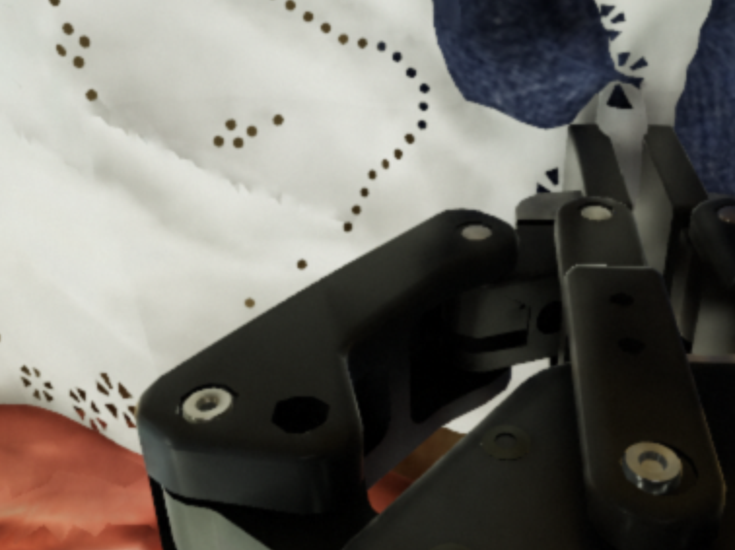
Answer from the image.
> How far away does pixel column 20, row 203 sit from the point where this was shot?
19.2 cm or so.
> What's the straight distance from pixel column 452, row 224 over to pixel column 374, row 63?
My estimate is 5.0 cm.
> How distant is pixel column 20, row 203 from pixel column 535, row 436?
Estimated: 13.9 cm.
> Can you tell if pixel column 603, row 471 is closer to the camera than pixel column 452, row 224? Return a boolean.
true
> What's the distance from my viewpoint to pixel column 535, row 436?
It's roughly 9.0 cm from the lens.
> What's the distance between pixel column 51, row 234 and pixel column 603, row 471?
It's about 15.0 cm.
